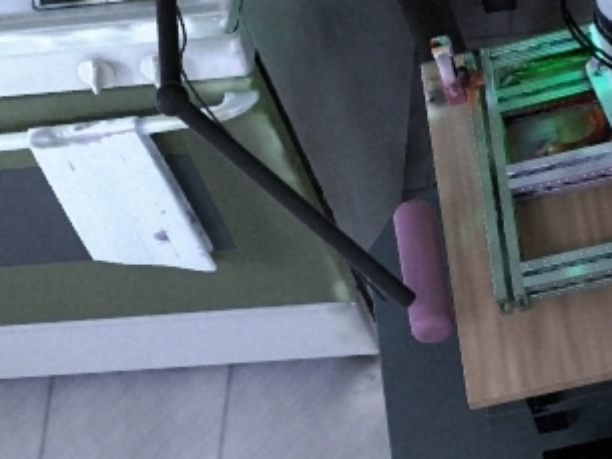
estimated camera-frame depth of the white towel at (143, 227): 4.5 meters
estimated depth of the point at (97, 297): 4.7 meters
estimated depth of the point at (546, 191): 4.1 meters
